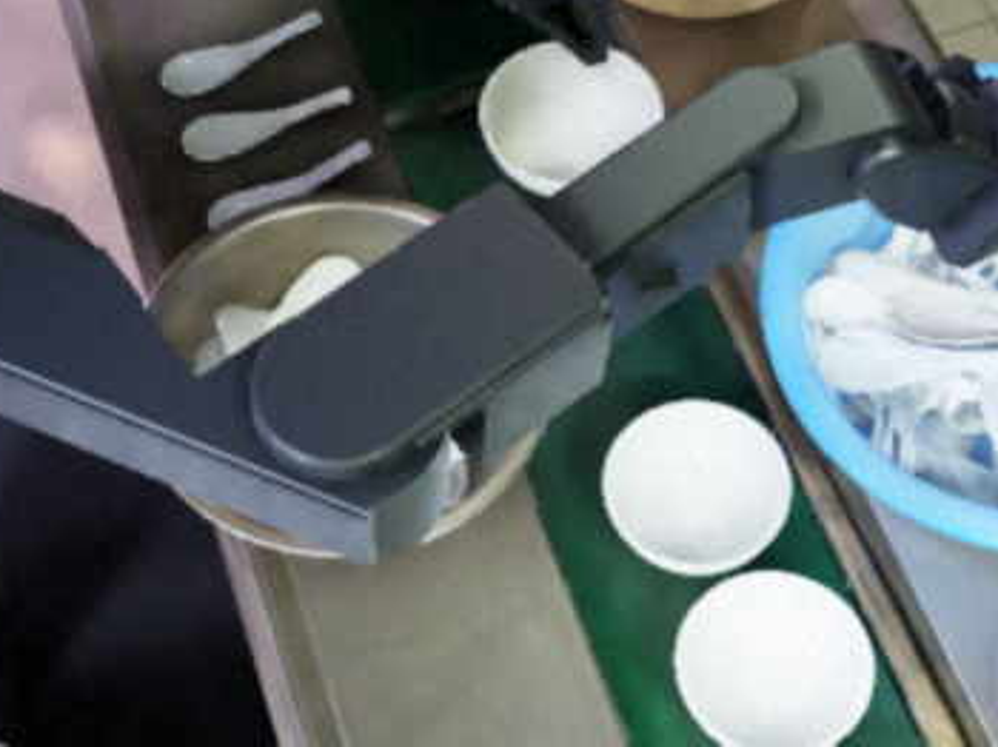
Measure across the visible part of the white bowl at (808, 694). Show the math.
Actual size ~ 11.6 cm
Edge pixels: (675, 658), (872, 658)
Size in pixels = 872 - 675 = 197 px
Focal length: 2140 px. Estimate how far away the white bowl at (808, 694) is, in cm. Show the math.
Distance = focal length * actual size / size in pixels = 2140 * 11.6 / 197 = 126.0 cm
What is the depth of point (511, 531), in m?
1.345
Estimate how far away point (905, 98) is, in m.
1.064
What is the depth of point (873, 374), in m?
1.293
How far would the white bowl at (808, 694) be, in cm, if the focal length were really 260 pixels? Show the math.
Distance = focal length * actual size / size in pixels = 260 * 11.6 / 197 = 15.3 cm
